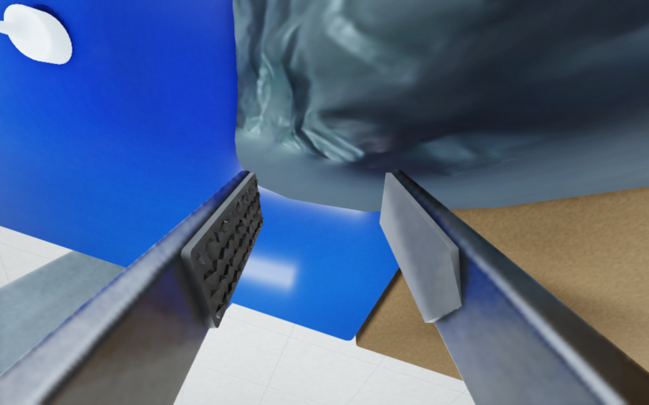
**At what distance from the camera does point (94, 280) appear (centimetres)?**
36.3 cm

**Can you estimate how far the nozzle cap seen at (27, 31) is from point (131, 403) (centimetres)?**
25.7 cm

**How far back from the lens is point (122, 292) (centimetres)?**
3.4 cm

**what is distance of point (122, 249) to the camera
In centimetres, please.**
24.1 cm

